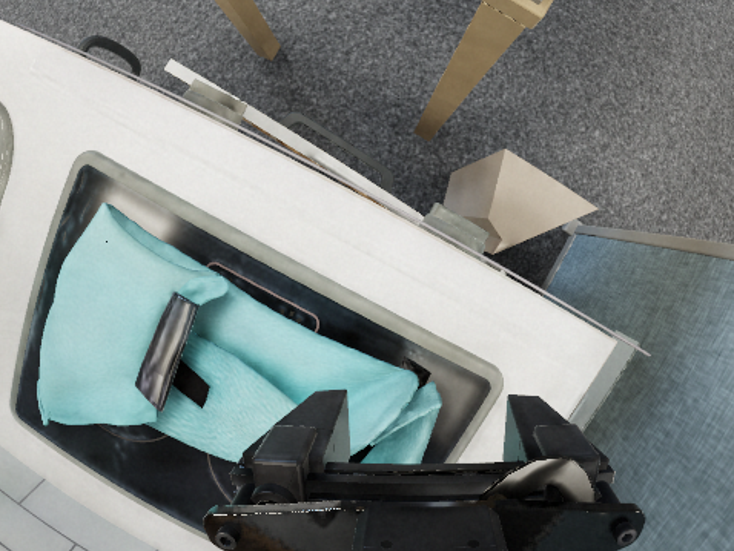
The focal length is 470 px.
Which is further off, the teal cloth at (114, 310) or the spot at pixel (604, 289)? It would be the spot at pixel (604, 289).
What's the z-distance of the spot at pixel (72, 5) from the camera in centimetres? Looks like 71.0 cm.
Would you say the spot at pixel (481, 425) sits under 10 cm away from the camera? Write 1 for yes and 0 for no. 0
